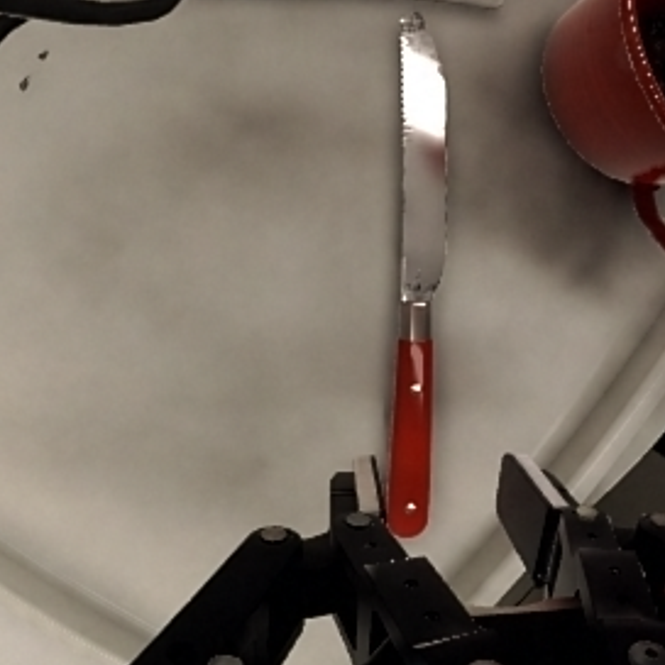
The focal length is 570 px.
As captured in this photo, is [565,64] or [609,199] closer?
[565,64]

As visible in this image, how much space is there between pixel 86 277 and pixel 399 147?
0.131 m

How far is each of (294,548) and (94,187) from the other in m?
0.165

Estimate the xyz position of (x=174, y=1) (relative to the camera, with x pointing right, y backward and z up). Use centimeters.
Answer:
(-3.1, -10.1, 6.9)

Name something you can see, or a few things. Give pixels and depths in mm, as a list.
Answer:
- knife (416,35): 195 mm

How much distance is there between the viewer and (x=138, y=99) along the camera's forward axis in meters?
0.200

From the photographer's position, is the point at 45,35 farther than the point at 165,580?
No

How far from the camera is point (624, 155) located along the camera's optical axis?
0.564 ft

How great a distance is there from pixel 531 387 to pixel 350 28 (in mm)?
159

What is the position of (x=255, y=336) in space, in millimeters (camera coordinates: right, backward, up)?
(-30, -218, -1)

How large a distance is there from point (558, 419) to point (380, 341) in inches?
3.34

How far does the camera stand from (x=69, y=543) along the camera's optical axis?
0.235 m

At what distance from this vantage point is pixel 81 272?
212mm

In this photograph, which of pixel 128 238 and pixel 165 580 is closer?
pixel 128 238

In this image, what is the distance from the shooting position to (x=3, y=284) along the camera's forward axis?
211mm

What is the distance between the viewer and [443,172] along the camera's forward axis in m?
0.206

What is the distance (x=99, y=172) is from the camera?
205mm

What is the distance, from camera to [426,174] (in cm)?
20.4
